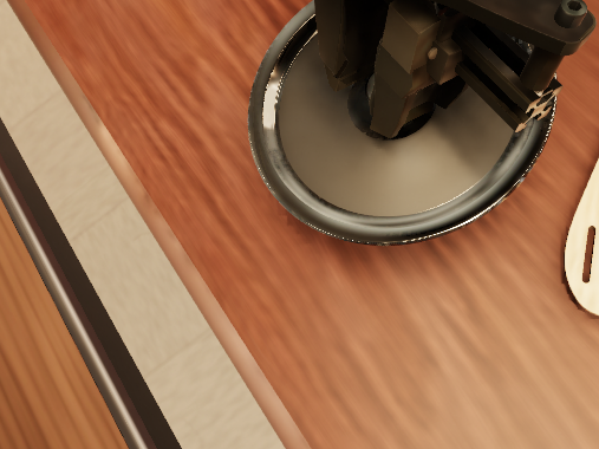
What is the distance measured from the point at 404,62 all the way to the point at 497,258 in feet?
0.323

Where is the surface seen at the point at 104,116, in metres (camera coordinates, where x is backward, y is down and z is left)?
(-0.292, -0.049, 0.089)

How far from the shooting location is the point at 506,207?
0.766 feet

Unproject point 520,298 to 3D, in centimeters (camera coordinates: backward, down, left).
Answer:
(-22.2, 2.6, -7.7)

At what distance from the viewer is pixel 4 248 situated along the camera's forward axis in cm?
16.4

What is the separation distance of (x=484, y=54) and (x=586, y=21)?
0.024 meters

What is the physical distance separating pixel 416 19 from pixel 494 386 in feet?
0.417

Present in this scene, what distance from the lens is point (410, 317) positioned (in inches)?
9.00

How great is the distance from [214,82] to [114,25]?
6.6cm

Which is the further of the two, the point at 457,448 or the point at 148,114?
the point at 148,114

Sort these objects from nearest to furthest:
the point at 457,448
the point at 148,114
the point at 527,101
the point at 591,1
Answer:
the point at 527,101 → the point at 457,448 → the point at 591,1 → the point at 148,114

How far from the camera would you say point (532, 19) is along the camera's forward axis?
128 millimetres

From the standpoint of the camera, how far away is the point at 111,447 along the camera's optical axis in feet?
0.457

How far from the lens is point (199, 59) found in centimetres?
28.9

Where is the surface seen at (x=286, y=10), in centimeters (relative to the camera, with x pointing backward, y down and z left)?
(-28.6, -9.4, 0.6)

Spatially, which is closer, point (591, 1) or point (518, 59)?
point (518, 59)

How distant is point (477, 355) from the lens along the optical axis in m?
0.219

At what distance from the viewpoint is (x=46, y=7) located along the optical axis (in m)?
0.323

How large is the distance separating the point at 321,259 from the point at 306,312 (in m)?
0.021

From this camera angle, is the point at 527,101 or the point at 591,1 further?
the point at 591,1

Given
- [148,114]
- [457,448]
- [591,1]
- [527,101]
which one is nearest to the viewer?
[527,101]

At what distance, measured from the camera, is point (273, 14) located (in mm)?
287
